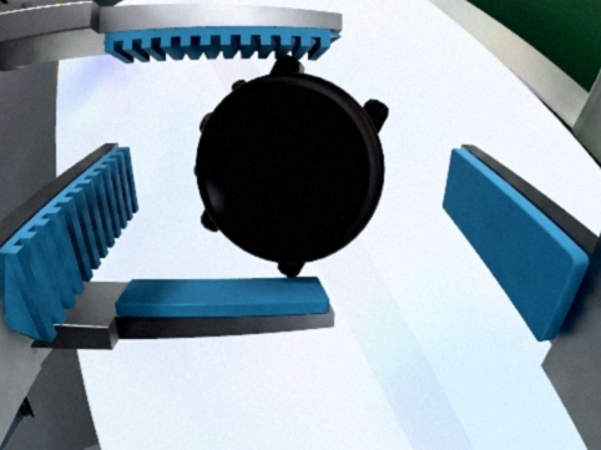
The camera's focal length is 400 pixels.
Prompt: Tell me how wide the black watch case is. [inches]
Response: ~1.8 in.

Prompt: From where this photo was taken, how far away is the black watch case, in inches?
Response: ~3.4 in.

